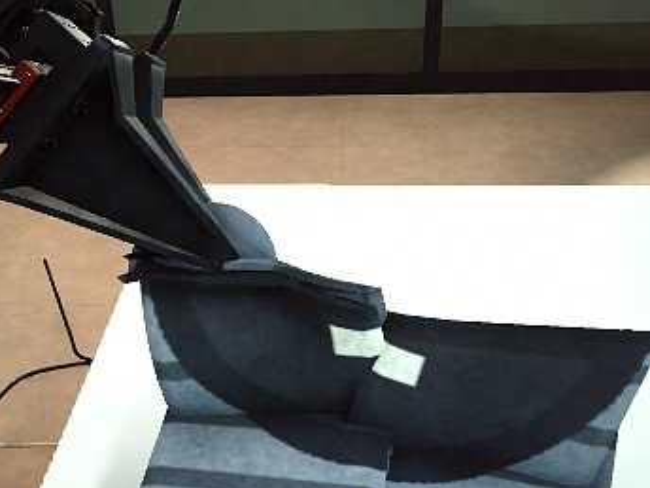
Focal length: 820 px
- viewer distance to the spot at pixel (78, 475): 37.3 cm.
- the spot at pixel (346, 303) z distance from camera: 26.6 cm.
- larger camera distance the spot at pixel (424, 320) or the spot at pixel (19, 156): The spot at pixel (424, 320).
- camera-to-spot at pixel (316, 313) distance: 27.3 cm.
- sensor-to-spot at pixel (65, 135) distance: 25.3 cm.
- the spot at pixel (67, 84) depth estimate: 22.7 cm.
